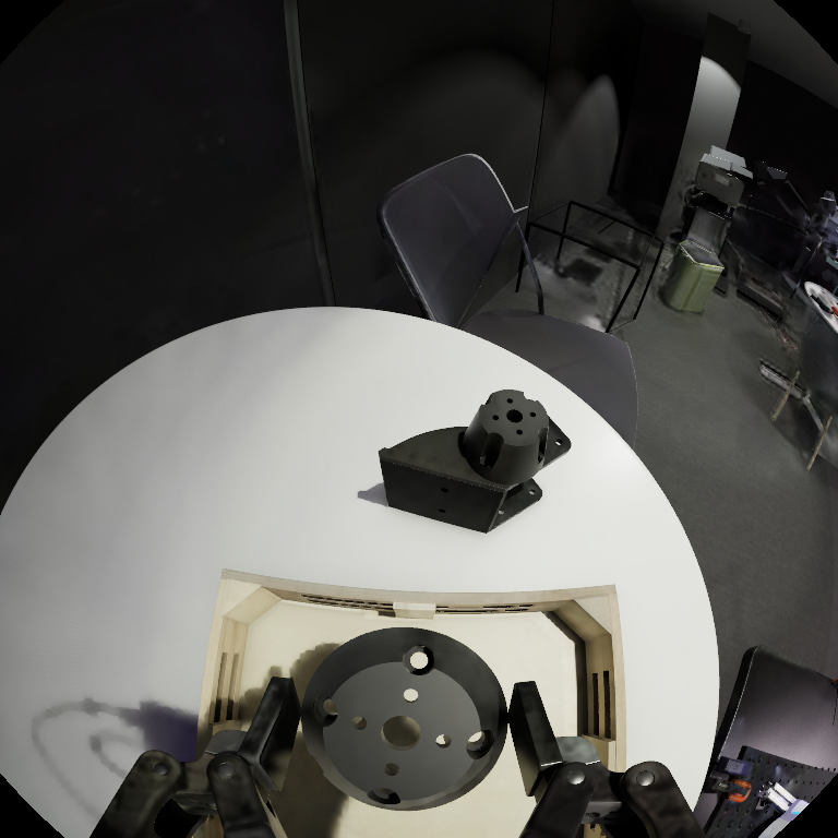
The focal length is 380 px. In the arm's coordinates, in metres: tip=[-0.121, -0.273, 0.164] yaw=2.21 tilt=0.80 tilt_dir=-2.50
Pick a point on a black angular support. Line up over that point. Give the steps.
Black angular support: at (427, 462)
Spot straight below the gripper: (412, 674)
Gap right in the picture: about 0.011 m
Gap up in the picture: about 0.144 m
Picture right, in the arm's axes = (cos(yaw), sin(yaw)) = (cos(2.21), sin(2.21)) = (-0.597, 0.803)
Picture up, in the arm's axes = (-sin(yaw), cos(yaw)) = (-0.803, -0.597)
Move = gap right * picture right + gap up * picture up = 0.011 * (-0.597, 0.803) + 0.144 * (-0.803, -0.597) = (-0.122, -0.077) m
Goal = tip + move = (-0.121, -0.273) + (-0.122, -0.077) = (-0.243, -0.350) m
Length of the move = sqrt((-0.122)^2 + (-0.077)^2) = 0.144 m
Already lined up (within 0.02 m)? 0.144 >= 0.02, so no
